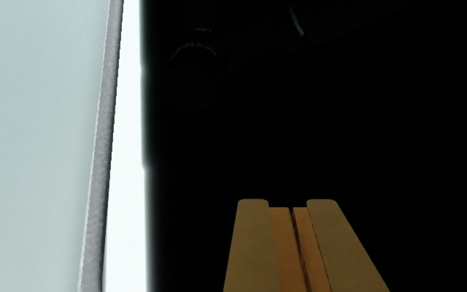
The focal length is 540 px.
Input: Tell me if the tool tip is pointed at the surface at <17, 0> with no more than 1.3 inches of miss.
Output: Nope.
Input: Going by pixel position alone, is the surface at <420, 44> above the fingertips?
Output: Yep.
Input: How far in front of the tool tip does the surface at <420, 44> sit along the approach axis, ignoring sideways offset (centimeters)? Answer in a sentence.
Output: The gripper's remaining advance to be level with the surface at <420, 44> is 5.6 centimeters.
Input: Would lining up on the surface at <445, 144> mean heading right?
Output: Yep.
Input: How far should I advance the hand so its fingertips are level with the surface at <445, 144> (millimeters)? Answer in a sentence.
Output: Along the tool axis, the surface at <445, 144> sits beyond the tool tip by 32 millimeters.
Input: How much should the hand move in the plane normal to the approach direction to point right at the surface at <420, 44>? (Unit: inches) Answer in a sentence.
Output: In the gripper's frame, pointing the fingers straight at the surface at <420, 44> calls for a shift of 1.4 inches right and 0.8 inches up.
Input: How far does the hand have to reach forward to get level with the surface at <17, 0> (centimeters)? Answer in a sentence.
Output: The forward distance from the fingertips along the tool axis to the surface at <17, 0> is 7.9 centimeters.
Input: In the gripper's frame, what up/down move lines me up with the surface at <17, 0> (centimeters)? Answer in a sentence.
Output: In the end effector's frame, the vertical correction needed to align with the surface at <17, 0> is 2.9 centimeters up.
